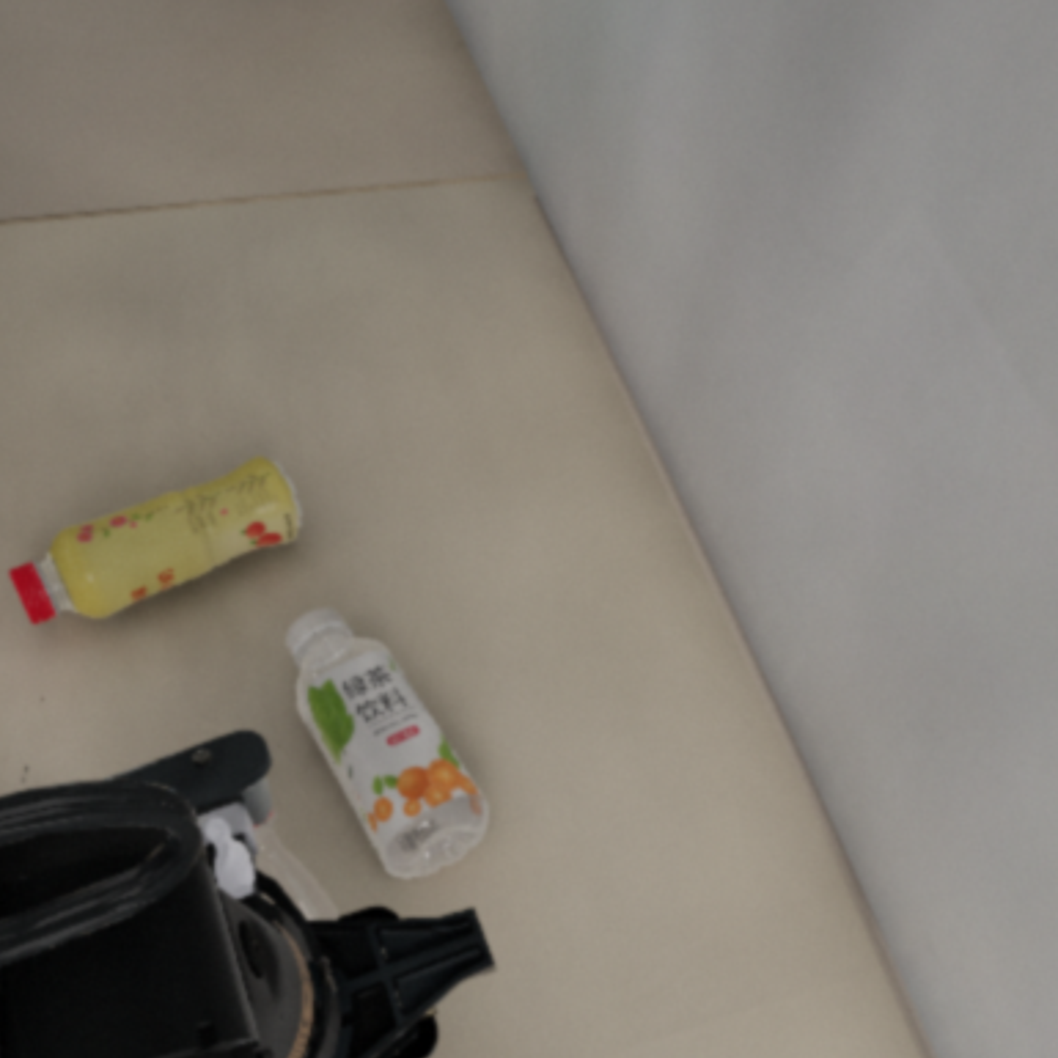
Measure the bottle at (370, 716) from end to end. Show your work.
Real size ≈ 16.5 cm
Edge pixels: (321, 626), (450, 862)
Size in the image = sqrt((450 - 321)^2 + (862 - 626)^2) = 269 px
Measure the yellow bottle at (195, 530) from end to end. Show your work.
Real size ≈ 17.8 cm
Edge pixels: (39, 589), (296, 493)
Size in the image = sqrt((296 - 39)^2 + (589 - 493)^2) = 274 px
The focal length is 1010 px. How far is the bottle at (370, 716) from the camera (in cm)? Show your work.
Distance from the camera = focal length * real size / size in the image = 1010 * 16.5 / 269 = 62.0 cm
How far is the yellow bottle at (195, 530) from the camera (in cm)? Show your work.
Distance from the camera = focal length * real size / size in the image = 1010 * 17.8 / 274 = 65.6 cm
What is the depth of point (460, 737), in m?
0.643
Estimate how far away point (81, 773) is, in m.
0.619
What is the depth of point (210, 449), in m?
0.791
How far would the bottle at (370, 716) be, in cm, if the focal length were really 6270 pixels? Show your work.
Distance from the camera = focal length * real size / size in the image = 6270 * 16.5 / 269 = 384.6 cm
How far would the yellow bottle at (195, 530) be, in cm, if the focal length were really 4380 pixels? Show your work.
Distance from the camera = focal length * real size / size in the image = 4380 * 17.8 / 274 = 284.5 cm
